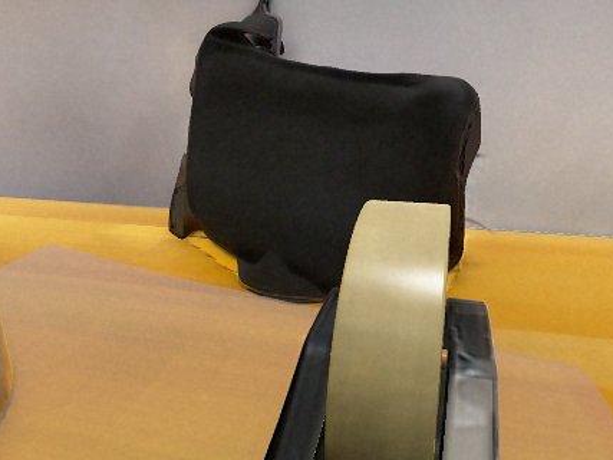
The fabric bag located at (x=282, y=203) has a depth from the camera of 331 mm.
In terms of distance to the camera, between point (x=359, y=178) and the yellowish tape roll located at (x=411, y=236) the larger belongs to point (x=359, y=178).
The real-world distance between the fabric bag located at (x=282, y=203) and point (x=315, y=157) is approximately 38 mm.
In camera coordinates, point (x=287, y=153) has a depth of 332 mm.
The distance from the camera to point (x=315, y=157) exceeds that to point (x=319, y=348) by 178 mm.
